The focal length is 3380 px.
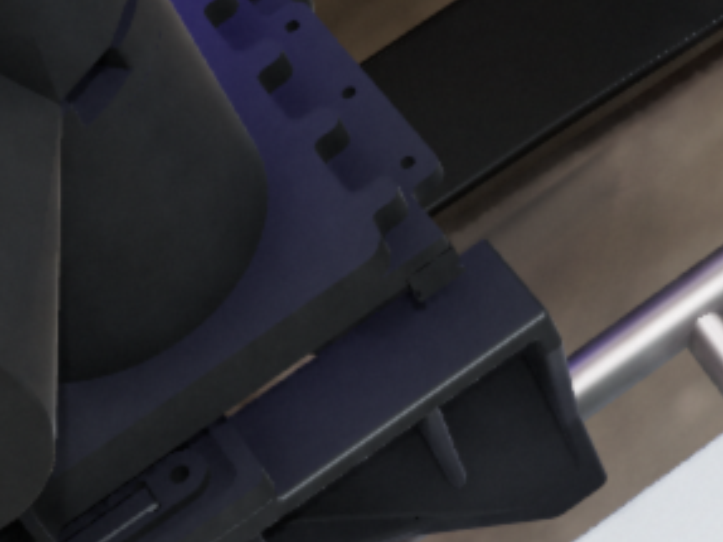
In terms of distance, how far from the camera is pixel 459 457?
22.71 inches

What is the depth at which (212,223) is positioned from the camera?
0.519 m

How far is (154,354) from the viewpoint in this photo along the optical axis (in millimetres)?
525

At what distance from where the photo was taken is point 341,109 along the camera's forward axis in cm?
55.0

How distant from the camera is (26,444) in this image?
1.405ft

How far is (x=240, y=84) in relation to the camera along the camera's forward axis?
55.3 cm

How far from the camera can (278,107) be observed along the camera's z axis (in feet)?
1.796

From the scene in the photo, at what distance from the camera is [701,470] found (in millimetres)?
560

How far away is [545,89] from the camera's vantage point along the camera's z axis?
1347 mm
